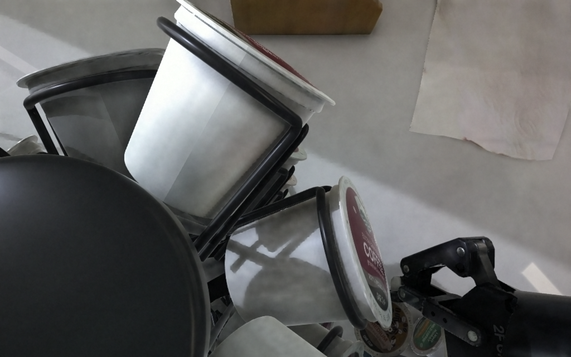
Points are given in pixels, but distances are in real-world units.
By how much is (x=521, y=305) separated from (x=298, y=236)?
0.15 metres

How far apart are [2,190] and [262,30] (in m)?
0.42

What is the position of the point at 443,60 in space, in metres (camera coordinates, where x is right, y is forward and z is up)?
(0.207, 0.453, 0.154)

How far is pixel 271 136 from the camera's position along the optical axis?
3.41 inches

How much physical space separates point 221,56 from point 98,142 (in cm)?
5.9

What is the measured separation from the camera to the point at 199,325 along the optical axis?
61 mm

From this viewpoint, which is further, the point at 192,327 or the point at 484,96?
the point at 484,96

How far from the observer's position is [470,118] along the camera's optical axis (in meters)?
0.44

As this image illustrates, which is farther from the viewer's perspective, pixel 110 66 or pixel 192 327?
pixel 110 66

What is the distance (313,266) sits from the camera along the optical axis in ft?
0.33

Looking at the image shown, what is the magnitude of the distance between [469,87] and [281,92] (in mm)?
451

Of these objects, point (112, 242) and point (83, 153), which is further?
point (83, 153)

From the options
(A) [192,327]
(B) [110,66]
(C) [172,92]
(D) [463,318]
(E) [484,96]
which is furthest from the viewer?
(E) [484,96]

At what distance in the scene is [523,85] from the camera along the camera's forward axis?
0.45 metres

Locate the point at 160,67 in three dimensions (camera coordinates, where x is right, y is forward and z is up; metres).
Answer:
(-0.031, 0.087, 0.028)

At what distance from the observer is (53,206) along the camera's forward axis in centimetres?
6.1

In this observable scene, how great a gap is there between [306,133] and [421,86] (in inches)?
15.62

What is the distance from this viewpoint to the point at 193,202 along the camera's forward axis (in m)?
0.09

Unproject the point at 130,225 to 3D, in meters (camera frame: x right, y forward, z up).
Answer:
(-0.028, 0.062, -0.008)

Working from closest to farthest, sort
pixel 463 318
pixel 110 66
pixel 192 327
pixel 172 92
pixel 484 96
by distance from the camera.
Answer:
1. pixel 192 327
2. pixel 172 92
3. pixel 110 66
4. pixel 463 318
5. pixel 484 96

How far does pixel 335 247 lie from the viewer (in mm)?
97

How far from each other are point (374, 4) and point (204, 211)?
1.271 feet

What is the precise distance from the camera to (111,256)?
0.06 meters
